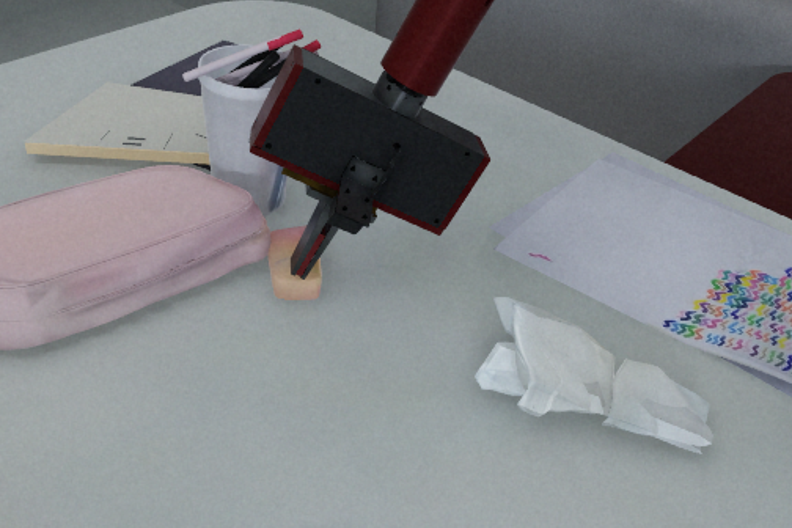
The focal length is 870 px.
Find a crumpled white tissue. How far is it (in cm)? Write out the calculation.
Position in the image: (580, 365)
Edge pixels: (496, 342), (711, 444)
Size in the image = √((711 - 496)² + (444 - 342)²) = 238 px
True size ≈ 15.9 cm
Depth = focal length × true size / size in the image = 870 × 15.9 / 238 = 58.1 cm
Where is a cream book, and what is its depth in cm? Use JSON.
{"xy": [151, 124], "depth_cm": 86.0}
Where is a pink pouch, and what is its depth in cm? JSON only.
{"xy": [25, 264], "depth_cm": 62.0}
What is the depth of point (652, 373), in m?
0.61
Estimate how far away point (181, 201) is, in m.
0.69
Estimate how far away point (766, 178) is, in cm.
110.3
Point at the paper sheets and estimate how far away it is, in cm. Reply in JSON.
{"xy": [585, 239], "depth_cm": 79.9}
